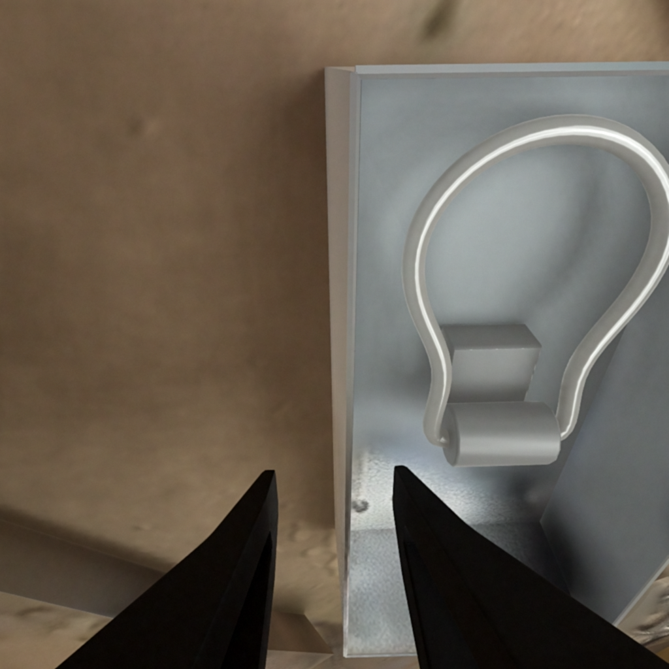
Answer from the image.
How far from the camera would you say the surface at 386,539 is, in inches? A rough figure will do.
8 inches
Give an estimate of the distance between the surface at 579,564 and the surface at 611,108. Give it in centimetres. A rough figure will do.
16 centimetres
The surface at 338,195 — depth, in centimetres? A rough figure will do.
8 centimetres
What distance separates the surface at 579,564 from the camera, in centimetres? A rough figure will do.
16 centimetres
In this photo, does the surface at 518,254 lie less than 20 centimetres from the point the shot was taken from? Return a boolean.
true
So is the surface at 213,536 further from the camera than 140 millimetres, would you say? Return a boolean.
false
